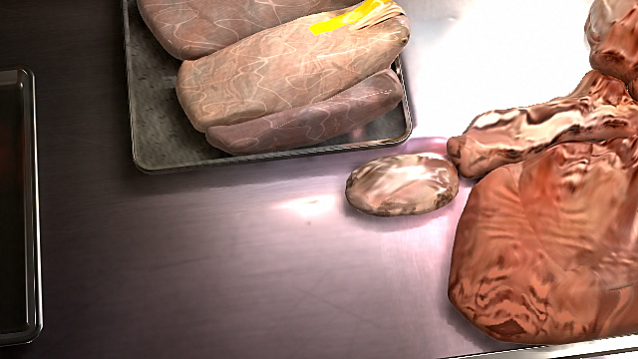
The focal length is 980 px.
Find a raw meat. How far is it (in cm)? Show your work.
Location: (402, 192)
Edges: (346, 185), (459, 185)
Size in pixels = 459 - 346 = 113 px
True size ≈ 19.1 cm
Distance = focal length * true size / size in pixels = 980 * 19.1 / 113 = 165.6 cm
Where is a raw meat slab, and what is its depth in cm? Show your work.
Location: (300, 119)
Edges: (220, 149), (401, 89)
Size in pixels = sqrt((401 - 220)^2 + (149 - 89)^2) = 191 px
True size ≈ 32.1 cm
Distance = focal length * true size / size in pixels = 980 * 32.1 / 191 = 164.7 cm
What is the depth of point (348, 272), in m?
1.618
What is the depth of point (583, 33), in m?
1.799
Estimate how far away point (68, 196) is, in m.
1.656
